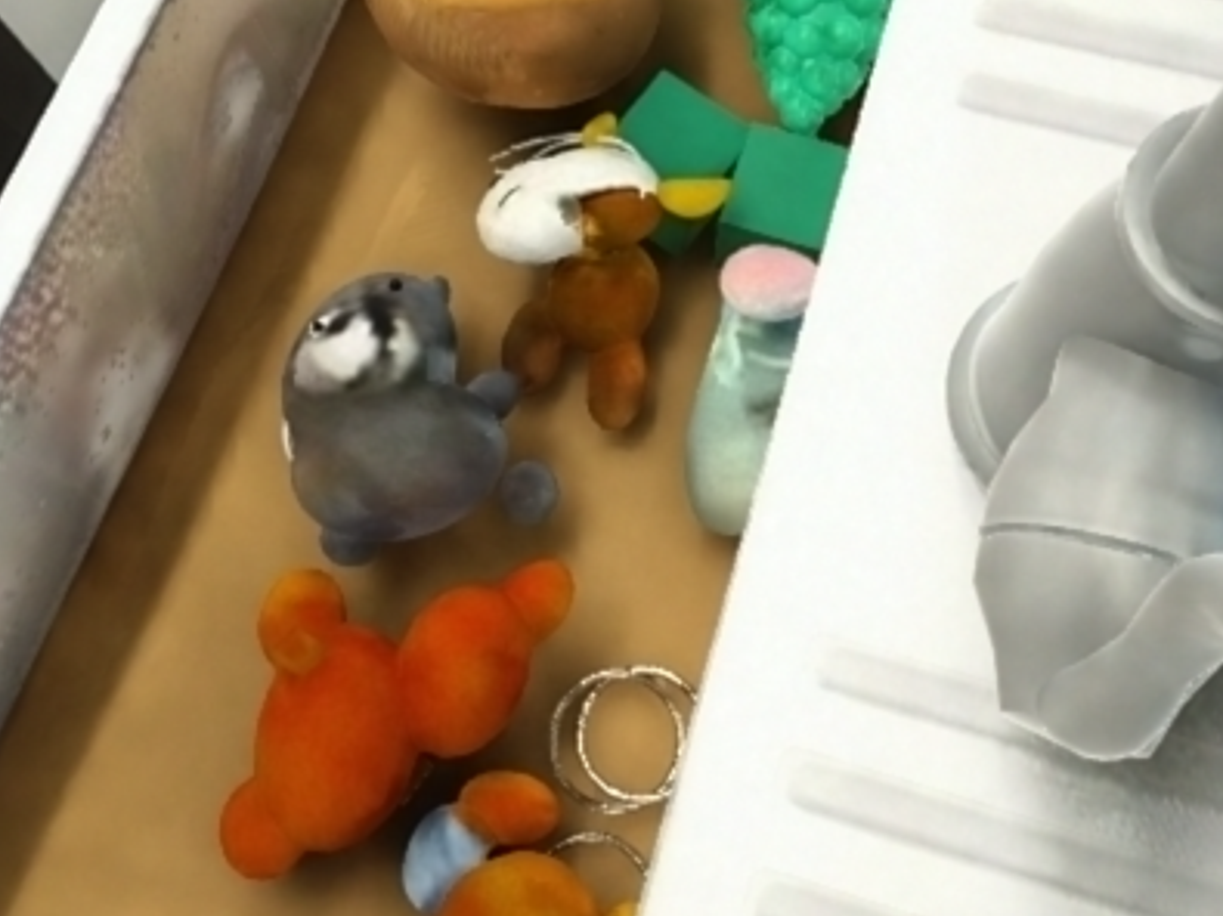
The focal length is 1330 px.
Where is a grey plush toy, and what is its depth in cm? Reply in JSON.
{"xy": [354, 481], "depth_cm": 27.2}
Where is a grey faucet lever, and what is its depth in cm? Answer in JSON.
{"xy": [1140, 546], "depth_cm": 15.6}
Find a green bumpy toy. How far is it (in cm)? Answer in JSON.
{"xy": [815, 4], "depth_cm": 34.1}
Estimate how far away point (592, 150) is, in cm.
31.7
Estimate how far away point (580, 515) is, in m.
0.32
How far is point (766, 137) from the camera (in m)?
0.33
